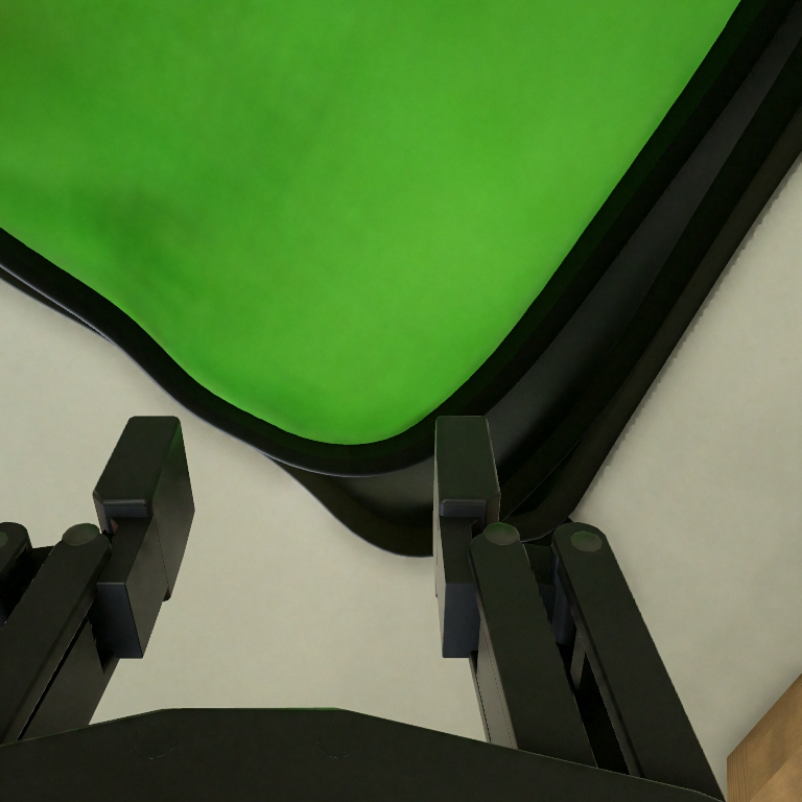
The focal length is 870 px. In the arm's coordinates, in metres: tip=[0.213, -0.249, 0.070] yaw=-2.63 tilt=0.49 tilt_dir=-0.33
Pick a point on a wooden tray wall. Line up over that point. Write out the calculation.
Wooden tray wall: pixel (739, 788)
Going straight down, the gripper lands at: (459, 377)
Gap right in the image ~ 0.068 m
Gap up in the image ~ -0.085 m
Image right, in the arm's axes = (cos(yaw), sin(yaw)) = (cos(-2.63), sin(-2.63)) = (-0.872, -0.490)
Image up, in the arm's axes = (-sin(yaw), cos(yaw)) = (0.490, -0.872)
Move = gap right * image right + gap up * image up = 0.068 * (-0.872, -0.490) + (-0.085) * (0.490, -0.872) = (-0.101, 0.041) m
New position = tip + move = (0.213, -0.249) + (-0.101, 0.041) = (0.112, -0.208) m
Distance to move = sqrt((-0.101)**2 + 0.041**2) = 0.109 m
Lined up to begin with (within 0.02 m)? 0.109 >= 0.02, so no
